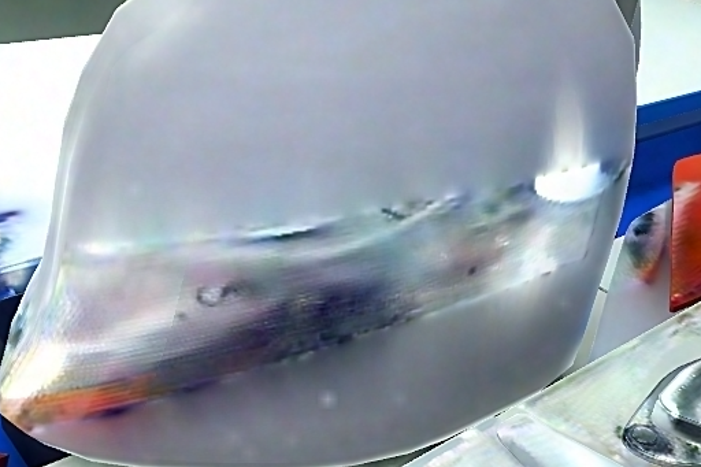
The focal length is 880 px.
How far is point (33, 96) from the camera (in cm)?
100.2
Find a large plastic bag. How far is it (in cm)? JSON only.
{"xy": [308, 169], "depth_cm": 44.3}
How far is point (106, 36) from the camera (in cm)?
52.5
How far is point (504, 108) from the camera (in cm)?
46.6
